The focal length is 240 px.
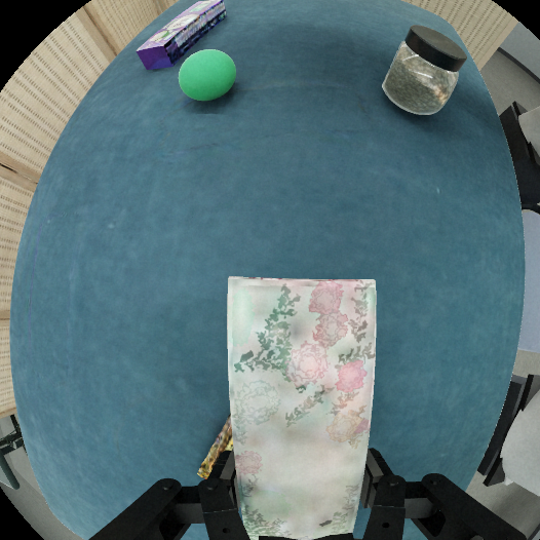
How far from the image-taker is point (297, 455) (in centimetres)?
8.0

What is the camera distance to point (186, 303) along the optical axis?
0.201 metres

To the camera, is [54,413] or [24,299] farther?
[24,299]

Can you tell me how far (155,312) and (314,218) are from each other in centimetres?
16.5

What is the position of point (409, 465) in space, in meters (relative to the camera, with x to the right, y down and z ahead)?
(0.141, 0.201, 0.162)

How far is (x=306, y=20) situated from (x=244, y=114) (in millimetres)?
283

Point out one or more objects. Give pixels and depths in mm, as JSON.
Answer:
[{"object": "purple box", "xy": [160, 48], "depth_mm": 214}, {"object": "green ball", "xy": [198, 84], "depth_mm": 191}, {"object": "glass jar", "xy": [421, 76], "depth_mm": 152}]

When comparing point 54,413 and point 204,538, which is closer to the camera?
point 204,538

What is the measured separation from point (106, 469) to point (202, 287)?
0.909 feet

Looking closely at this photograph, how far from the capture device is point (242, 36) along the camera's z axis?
257 mm

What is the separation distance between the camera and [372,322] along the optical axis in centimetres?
8.6

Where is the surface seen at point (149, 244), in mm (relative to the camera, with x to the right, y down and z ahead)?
(-115, -25, 212)

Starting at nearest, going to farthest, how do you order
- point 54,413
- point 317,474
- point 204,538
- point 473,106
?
point 317,474, point 204,538, point 54,413, point 473,106

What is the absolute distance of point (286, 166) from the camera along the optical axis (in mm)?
213

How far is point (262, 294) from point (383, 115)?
26.0 cm

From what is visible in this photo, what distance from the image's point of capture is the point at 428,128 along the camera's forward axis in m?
0.212

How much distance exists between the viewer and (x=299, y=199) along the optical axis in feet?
0.681

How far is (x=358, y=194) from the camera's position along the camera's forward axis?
0.205 meters
